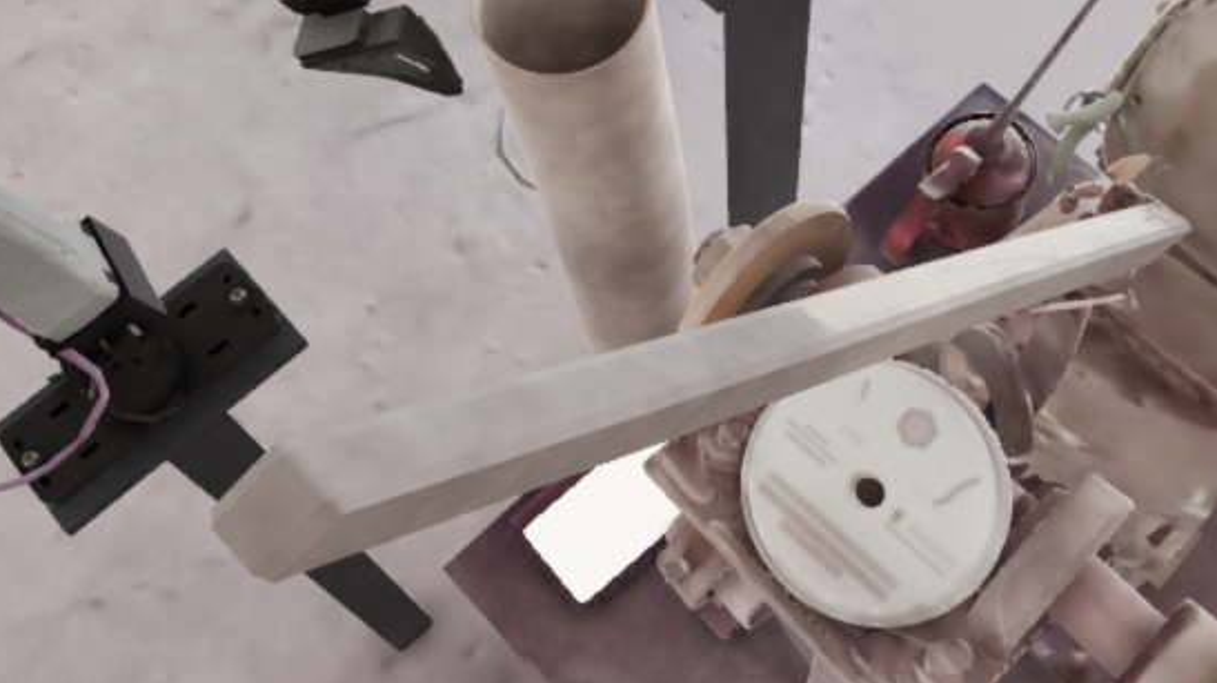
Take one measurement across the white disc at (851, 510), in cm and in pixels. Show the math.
Physical size ≈ 11.9 cm
Opposite edges: (754, 547), (1003, 453)
Apparent size = √((1003 − 754)² + (547 − 453)²) = 266 px
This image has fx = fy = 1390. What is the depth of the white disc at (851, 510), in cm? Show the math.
Depth = focal length × physical size / apparent size = 1390 × 11.9 / 266 = 62.2 cm
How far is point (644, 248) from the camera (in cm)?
105.4
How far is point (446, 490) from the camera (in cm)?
28.5
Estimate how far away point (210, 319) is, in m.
0.980
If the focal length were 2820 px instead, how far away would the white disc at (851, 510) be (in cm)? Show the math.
Depth = focal length × physical size / apparent size = 2820 × 11.9 / 266 = 126.2 cm
